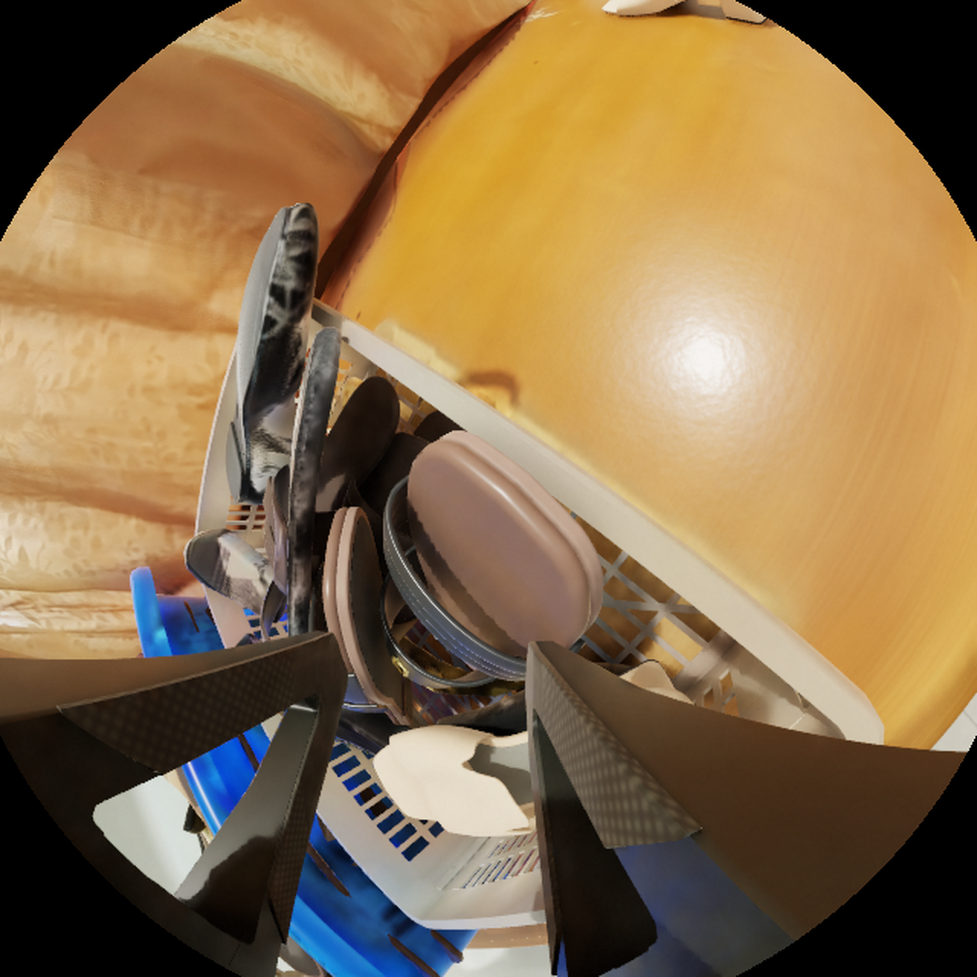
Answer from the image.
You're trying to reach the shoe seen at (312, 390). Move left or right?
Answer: Left
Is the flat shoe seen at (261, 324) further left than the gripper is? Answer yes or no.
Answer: Yes
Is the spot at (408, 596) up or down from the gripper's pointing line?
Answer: Down
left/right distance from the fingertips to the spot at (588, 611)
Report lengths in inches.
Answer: Right 1.5 inches
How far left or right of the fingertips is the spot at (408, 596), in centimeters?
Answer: Left 1.7 centimeters
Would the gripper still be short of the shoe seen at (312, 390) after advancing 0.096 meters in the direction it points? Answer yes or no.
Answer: No
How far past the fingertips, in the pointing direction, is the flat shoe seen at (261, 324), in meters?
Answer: 0.086 meters
